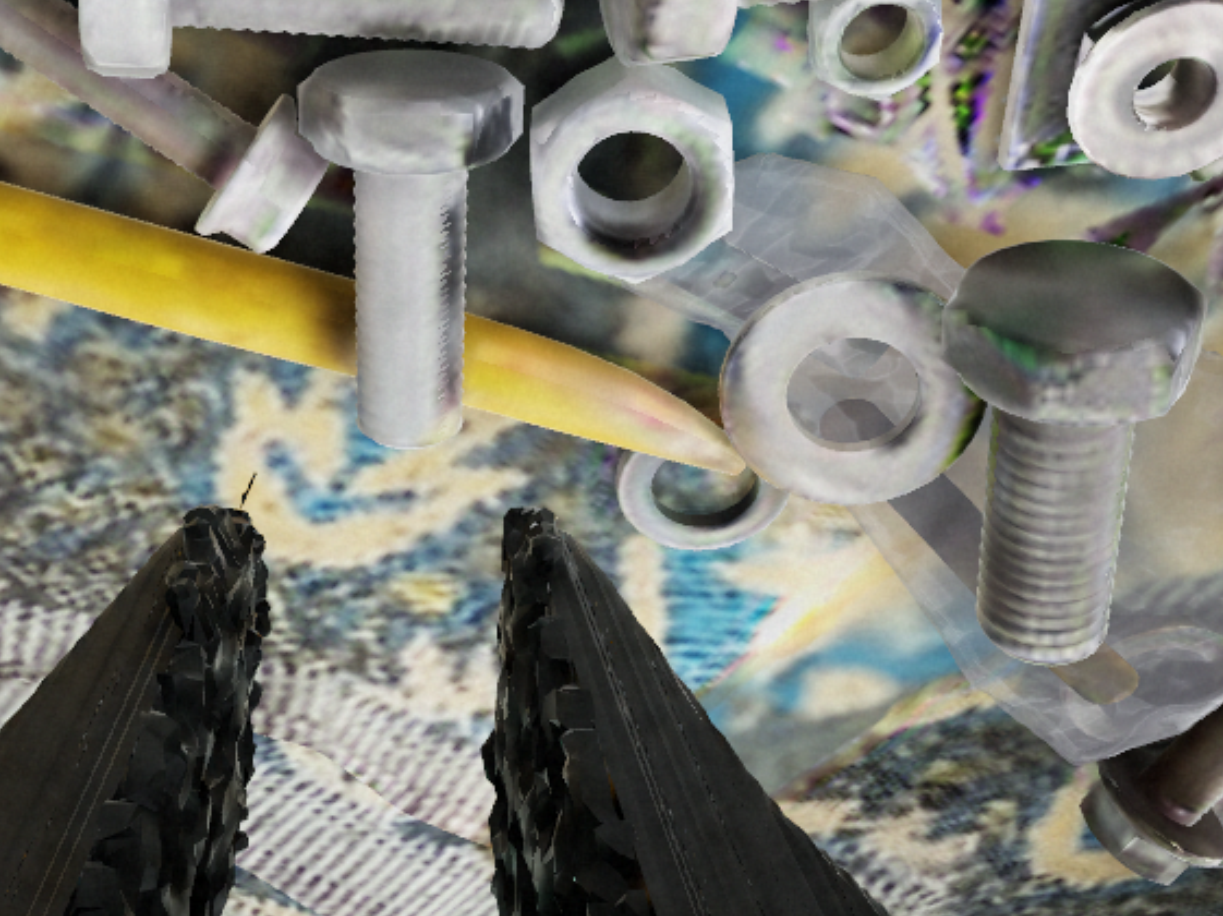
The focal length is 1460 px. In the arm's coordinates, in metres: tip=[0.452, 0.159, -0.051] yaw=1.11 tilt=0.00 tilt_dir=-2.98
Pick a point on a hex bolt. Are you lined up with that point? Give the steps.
Hex bolt: pixel (461, 107)
Going straight down, the gripper lands at: (390, 336)
Gap right in the picture ≈ 0.005 m
Gap up in the picture ≈ 0.022 m
Picture right, in the arm's axes = (cos(yaw), sin(yaw)) = (cos(1.11), sin(1.11)) = (0.445, 0.896)
Picture up, in the arm's axes = (-sin(yaw), cos(yaw)) = (-0.896, 0.445)
Move = gap right · picture right + gap up · picture up = 0.005 · (0.445, 0.896) + 0.022 · (-0.896, 0.445) = (-0.017, 0.014) m
Goal = tip + move = (0.452, 0.159) + (-0.017, 0.014) = (0.435, 0.173) m
Length of the move = √((-0.017)² + 0.014²) = 0.022 m
Lined up (within 0.02 m)? 0.022 ≥ 0.02, so no
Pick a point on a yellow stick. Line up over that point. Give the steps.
Yellow stick: pixel (267, 291)
Going straight down, the gripper lands at: (390, 336)
Gap right in the picture ≈ -0.012 m
Gap up in the picture ≈ -0.001 m
Picture right, in the arm's axes = (cos(yaw), sin(yaw)) = (cos(1.11), sin(1.11)) = (0.445, 0.896)
Picture up, in the arm's axes = (-sin(yaw), cos(yaw)) = (-0.896, 0.445)
Move = gap right · picture right + gap up · picture up = -0.012 · (0.445, 0.896) + (-0.001) · (-0.896, 0.445) = (-0.004, -0.011) m
Goal = tip + move = (0.452, 0.159) + (-0.004, -0.011) = (0.448, 0.148) m
Length of the move = √((-0.004)² + (-0.011)²) = 0.012 m
Already lined up (within 0.02 m)? 0.012 < 0.02, so yes
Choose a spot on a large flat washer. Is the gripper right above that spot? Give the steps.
Large flat washer: pixel (942, 413)
Going straight down, the gripper lands at: (390, 336)
Gap right in the picture ≈ 0.052 m
Gap up in the picture ≈ -0.010 m
Picture right, in the arm's axes = (cos(yaw), sin(yaw)) = (cos(1.11), sin(1.11)) = (0.445, 0.896)
Picture up, in the arm's axes = (-sin(yaw), cos(yaw)) = (-0.896, 0.445)
Move = gap right · picture right + gap up · picture up = 0.052 · (0.445, 0.896) + (-0.010) · (-0.896, 0.445) = (0.032, 0.042) m
Goal = tip + move = (0.452, 0.159) + (0.032, 0.042) = (0.484, 0.201) m
Length of the move = √(0.032² + 0.042²) = 0.053 m
Lined up (within 0.02 m)? 0.053 ≥ 0.02, so no
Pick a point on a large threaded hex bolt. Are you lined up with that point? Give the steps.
Large threaded hex bolt: pixel (1058, 413)
Going straight down, the gripper lands at: (390, 336)
Gap right in the picture ≈ 0.055 m
Gap up in the picture ≈ 0.003 m
Picture right, in the arm's axes = (cos(yaw), sin(yaw)) = (cos(1.11), sin(1.11)) = (0.445, 0.896)
Picture up, in the arm's axes = (-sin(yaw), cos(yaw)) = (-0.896, 0.445)
Move = gap right · picture right + gap up · picture up = 0.055 · (0.445, 0.896) + 0.003 · (-0.896, 0.445) = (0.022, 0.051) m
Goal = tip + move = (0.452, 0.159) + (0.022, 0.051) = (0.474, 0.210) m
Length of the move = √(0.022² + 0.051²) = 0.056 m
Lined up (within 0.02 m)? 0.056 ≥ 0.02, so no
